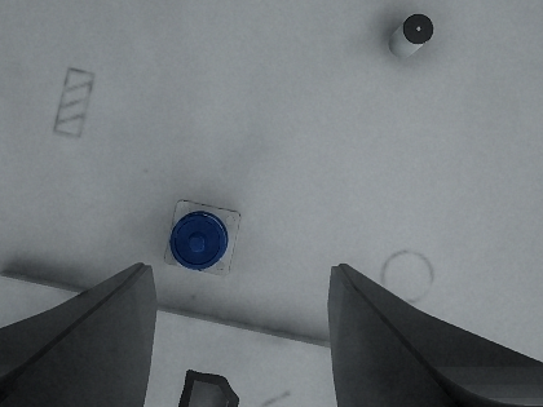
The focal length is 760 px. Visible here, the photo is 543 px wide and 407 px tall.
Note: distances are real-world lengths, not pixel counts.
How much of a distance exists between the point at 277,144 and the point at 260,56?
0.081ft

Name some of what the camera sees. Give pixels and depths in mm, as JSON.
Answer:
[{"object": "blue stepped cylinder", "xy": [202, 235], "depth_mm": 181}]

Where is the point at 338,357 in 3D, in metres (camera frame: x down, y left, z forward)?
(0.024, -0.010, 0.120)

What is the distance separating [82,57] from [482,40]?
11.0 centimetres

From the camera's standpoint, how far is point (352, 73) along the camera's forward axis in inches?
8.22

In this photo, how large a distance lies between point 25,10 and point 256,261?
0.305 feet

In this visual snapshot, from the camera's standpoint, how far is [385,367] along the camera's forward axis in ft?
0.270

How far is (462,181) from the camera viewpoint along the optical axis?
0.210 m

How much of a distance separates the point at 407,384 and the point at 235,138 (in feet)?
0.463

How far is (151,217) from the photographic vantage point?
207 millimetres

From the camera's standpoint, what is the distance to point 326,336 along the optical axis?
0.209m

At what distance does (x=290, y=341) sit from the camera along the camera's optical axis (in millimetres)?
200

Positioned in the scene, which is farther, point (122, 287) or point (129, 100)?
point (129, 100)

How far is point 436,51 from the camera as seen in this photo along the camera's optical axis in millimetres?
210

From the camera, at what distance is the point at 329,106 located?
209 mm

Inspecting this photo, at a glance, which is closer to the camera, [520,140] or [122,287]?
[122,287]

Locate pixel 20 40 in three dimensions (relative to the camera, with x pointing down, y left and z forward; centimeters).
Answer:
(-4.4, 6.8, 20.5)
